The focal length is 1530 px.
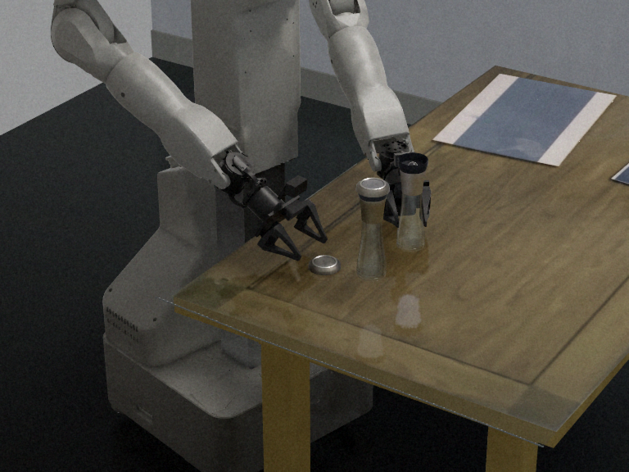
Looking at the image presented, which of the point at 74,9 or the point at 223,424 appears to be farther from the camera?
the point at 223,424

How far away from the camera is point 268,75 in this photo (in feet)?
10.814

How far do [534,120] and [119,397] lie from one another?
3.989ft

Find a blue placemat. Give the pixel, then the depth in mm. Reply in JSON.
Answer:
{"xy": [554, 120], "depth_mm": 3581}

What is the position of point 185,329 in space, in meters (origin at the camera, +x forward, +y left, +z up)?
(3.651, 0.308, -0.224)

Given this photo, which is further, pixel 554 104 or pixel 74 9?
pixel 554 104

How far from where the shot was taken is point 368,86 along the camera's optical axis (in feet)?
10.608

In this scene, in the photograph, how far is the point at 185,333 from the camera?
11.996ft

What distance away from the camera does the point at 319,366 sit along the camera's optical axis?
11.952ft

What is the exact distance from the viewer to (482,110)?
3.635m

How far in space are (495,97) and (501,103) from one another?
1.58 inches

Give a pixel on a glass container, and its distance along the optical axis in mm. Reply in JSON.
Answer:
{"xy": [373, 232], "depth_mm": 2896}

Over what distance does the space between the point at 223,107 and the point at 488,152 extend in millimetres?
607

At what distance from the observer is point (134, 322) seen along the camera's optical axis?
361.9 centimetres

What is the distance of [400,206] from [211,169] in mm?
395

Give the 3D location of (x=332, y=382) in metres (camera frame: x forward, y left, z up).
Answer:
(3.658, -0.044, -0.349)

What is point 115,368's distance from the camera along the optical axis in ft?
12.282

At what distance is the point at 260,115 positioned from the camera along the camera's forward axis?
332.2 centimetres

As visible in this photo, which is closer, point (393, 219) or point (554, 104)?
point (393, 219)
